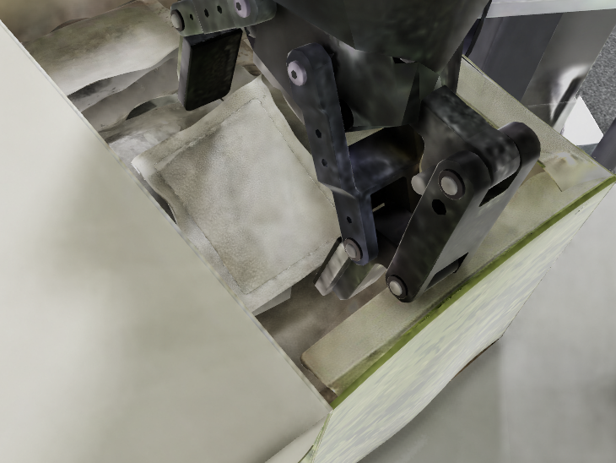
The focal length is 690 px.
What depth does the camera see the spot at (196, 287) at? Approx. 7.7 inches
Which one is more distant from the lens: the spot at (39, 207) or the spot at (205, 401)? The spot at (39, 207)
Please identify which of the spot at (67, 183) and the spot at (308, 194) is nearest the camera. The spot at (67, 183)
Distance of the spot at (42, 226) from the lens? Approx. 8.0 inches
